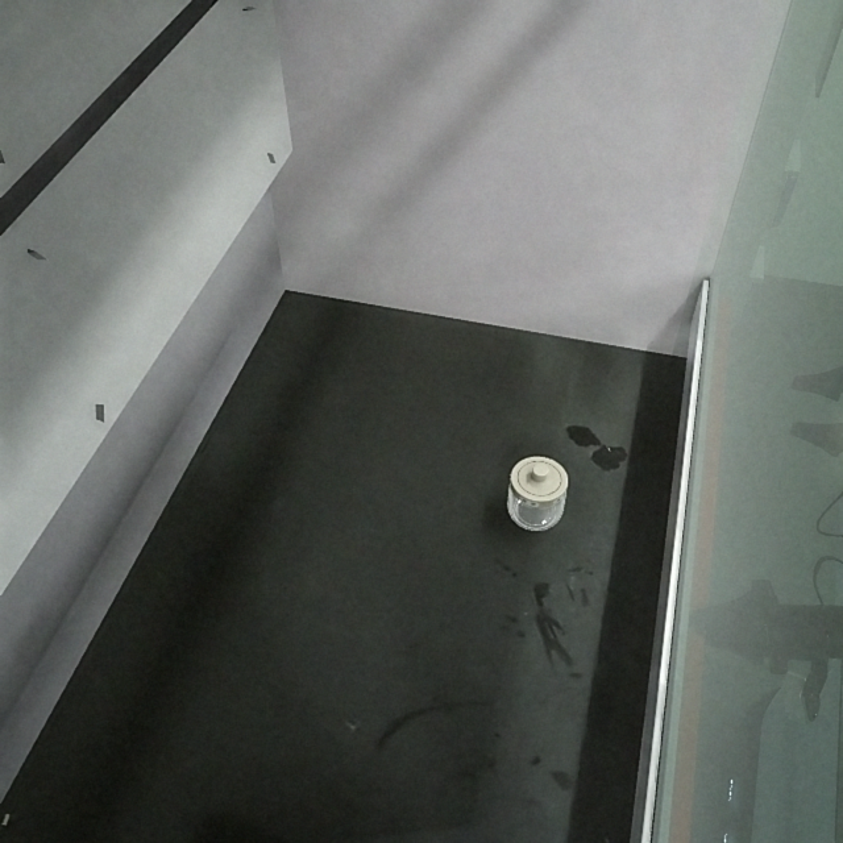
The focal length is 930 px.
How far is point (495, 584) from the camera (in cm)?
127.7
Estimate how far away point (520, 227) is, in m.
1.457
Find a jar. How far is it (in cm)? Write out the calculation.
Position in the image: (551, 505)
Opposite edges: (531, 530), (542, 457)
Span in pixels = sqrt((542 - 531)^2 + (530 - 457)^2) = 74 px
Actual span ≈ 10.5 cm
Distance = focal length * actual span / span in pixels = 930 * 10.5 / 74 = 132.0 cm
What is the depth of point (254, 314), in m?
1.568
